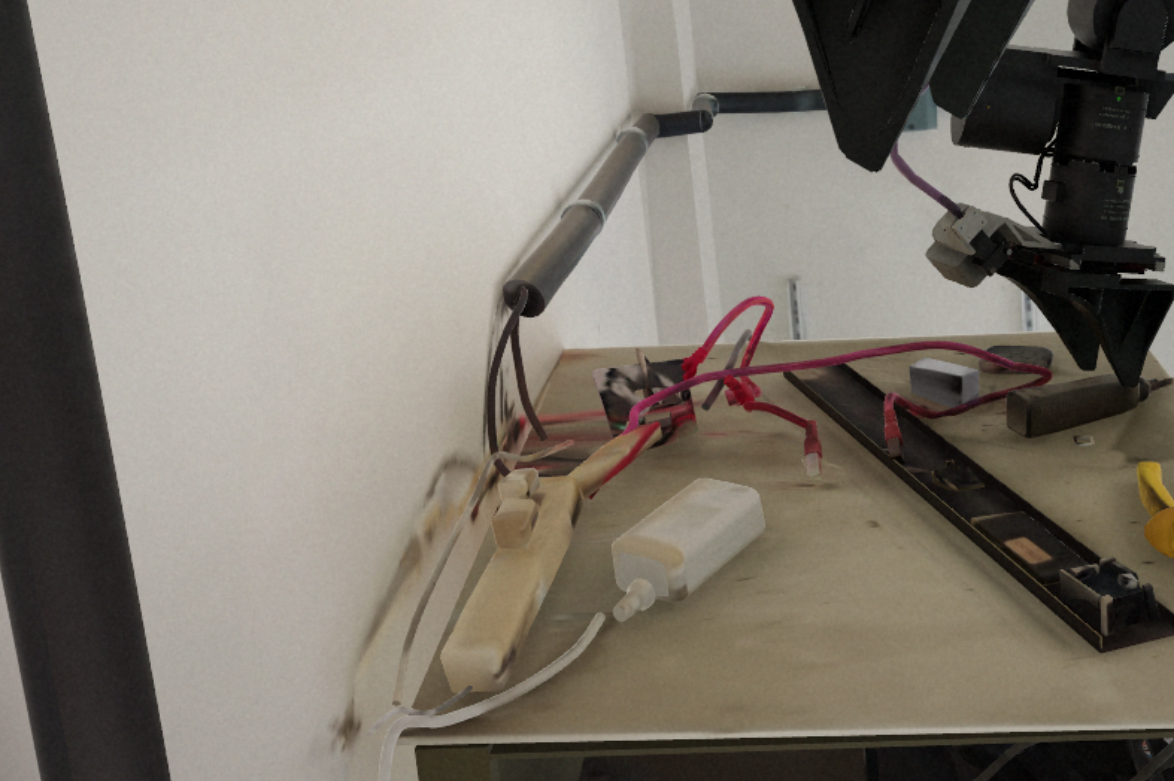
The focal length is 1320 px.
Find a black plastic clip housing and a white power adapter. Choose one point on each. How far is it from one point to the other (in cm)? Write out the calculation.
Black plastic clip housing: pixel (1097, 589), depth ≈ 67.7 cm
White power adapter: pixel (689, 520), depth ≈ 73.5 cm
Difference in the image plane ≈ 21.2 cm
Depth difference = 73.5 − 67.7 = 5.8 cm
Distance = √(difference in the image plane² + depth difference²) = √(21.2² + 5.8²) = 22.0 cm
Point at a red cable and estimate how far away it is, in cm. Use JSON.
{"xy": [895, 443], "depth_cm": 86.3}
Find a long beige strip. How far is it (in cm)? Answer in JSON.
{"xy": [533, 514], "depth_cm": 73.7}
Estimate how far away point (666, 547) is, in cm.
70.4
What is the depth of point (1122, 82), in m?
0.898
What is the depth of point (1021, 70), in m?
0.881
